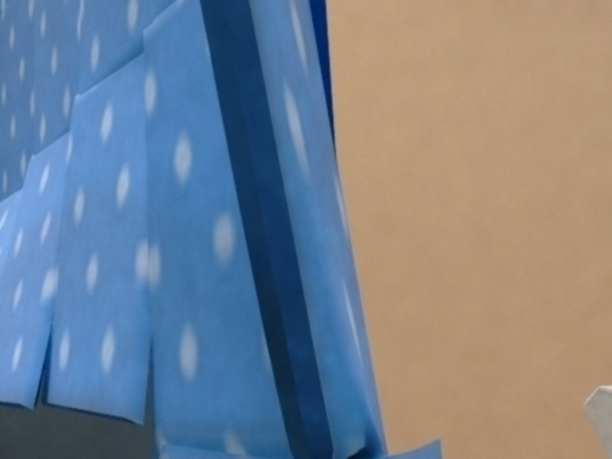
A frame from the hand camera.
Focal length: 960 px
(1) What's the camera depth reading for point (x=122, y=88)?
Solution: 226 millimetres
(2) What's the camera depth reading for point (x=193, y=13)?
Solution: 178 millimetres
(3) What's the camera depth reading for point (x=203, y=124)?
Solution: 172 millimetres
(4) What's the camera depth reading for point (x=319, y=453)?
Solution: 79 millimetres
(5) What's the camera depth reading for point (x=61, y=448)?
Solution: 429 millimetres
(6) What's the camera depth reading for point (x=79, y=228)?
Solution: 244 millimetres
